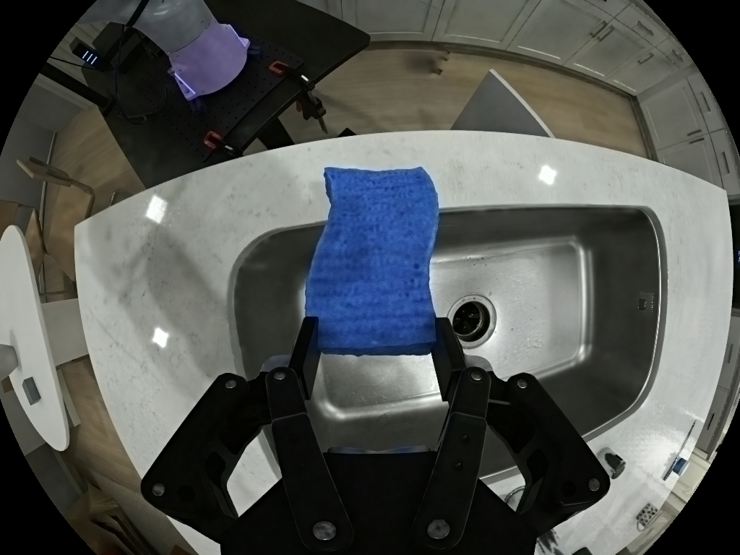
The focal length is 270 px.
Range to the blue sponge at column 381, row 246? (in inches)

5.7 inches

Range to the dining chair at column 77, row 200? (in inches)

27.7 inches

Range to the point at column 472, row 17? (in inches)

32.8 inches

Range to the point at column 282, row 399? (in inches)

3.1 inches

Range to the point at column 494, row 28? (in inches)

34.9 inches

Range to the point at column 446, row 136? (in inches)

10.7 inches

Order the point at column 616, row 201 and the point at column 550, row 326 by distance to the camera: which is closest?

the point at column 616, row 201

What is the distance between the camera and the point at column 641, row 181? (in inches)

11.0 inches

